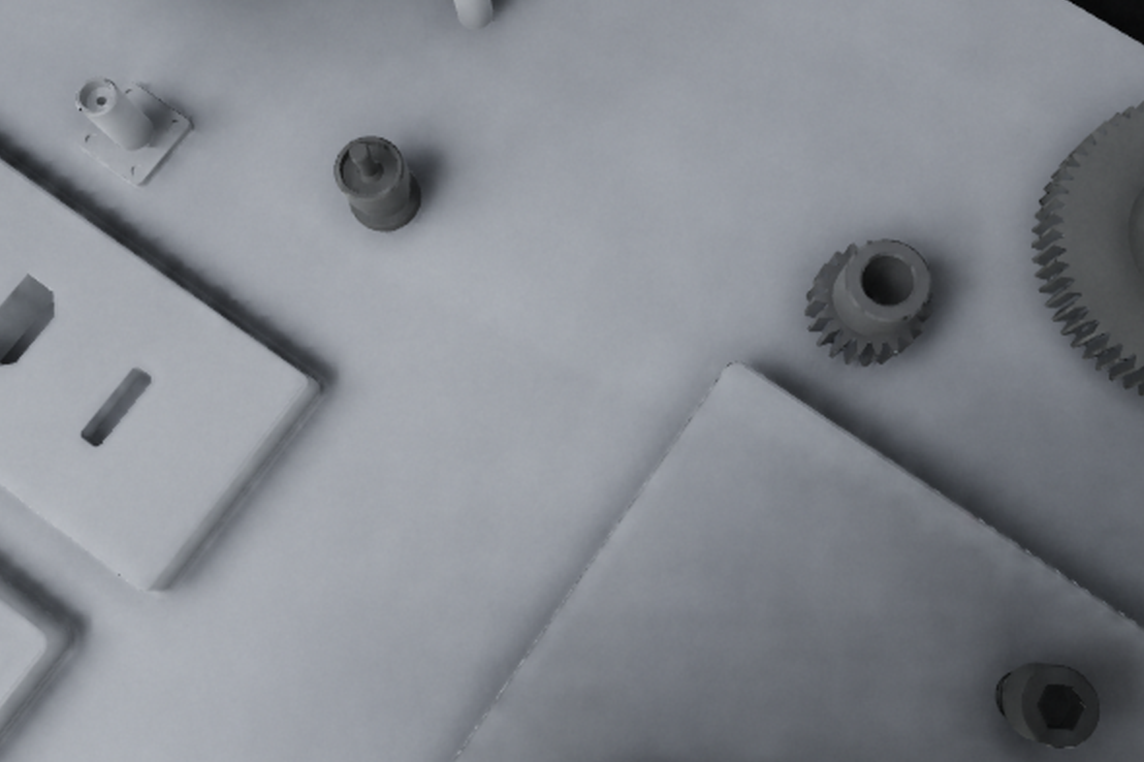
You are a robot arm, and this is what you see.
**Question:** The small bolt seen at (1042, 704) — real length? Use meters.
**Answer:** 0.02 m

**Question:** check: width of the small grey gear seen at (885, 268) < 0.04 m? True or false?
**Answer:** true

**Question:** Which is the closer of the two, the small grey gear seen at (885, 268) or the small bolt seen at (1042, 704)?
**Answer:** the small bolt

